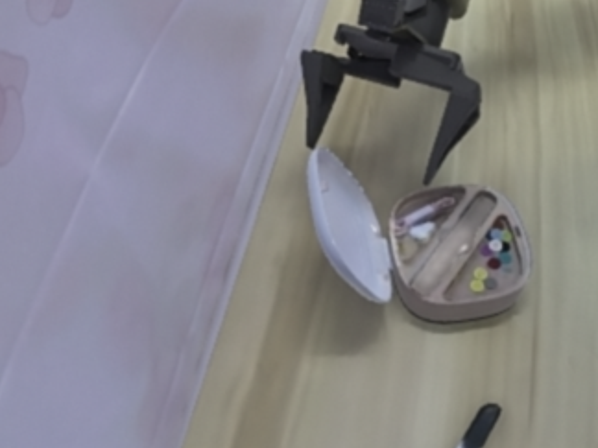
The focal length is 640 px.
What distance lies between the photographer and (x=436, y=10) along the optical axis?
476mm

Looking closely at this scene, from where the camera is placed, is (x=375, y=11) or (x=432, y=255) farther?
(x=432, y=255)

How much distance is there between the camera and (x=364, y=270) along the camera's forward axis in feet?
1.644

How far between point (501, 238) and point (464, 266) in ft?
0.139

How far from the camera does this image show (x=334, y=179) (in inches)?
20.31

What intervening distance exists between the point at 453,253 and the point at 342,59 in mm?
191

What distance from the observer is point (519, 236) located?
51.5cm

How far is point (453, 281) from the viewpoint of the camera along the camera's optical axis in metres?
0.500

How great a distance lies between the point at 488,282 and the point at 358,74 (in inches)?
8.11

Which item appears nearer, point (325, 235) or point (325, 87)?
point (325, 235)

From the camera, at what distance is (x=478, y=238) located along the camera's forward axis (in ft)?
1.698

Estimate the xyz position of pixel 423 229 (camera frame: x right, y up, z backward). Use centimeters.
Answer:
(10.6, -0.5, -53.2)

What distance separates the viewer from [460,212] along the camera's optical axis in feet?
1.753

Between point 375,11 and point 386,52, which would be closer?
point 375,11

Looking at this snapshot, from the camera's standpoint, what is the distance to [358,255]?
504mm

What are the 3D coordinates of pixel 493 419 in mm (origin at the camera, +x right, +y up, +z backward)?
(149, -149, -455)

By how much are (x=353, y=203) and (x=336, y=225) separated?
0.057 metres
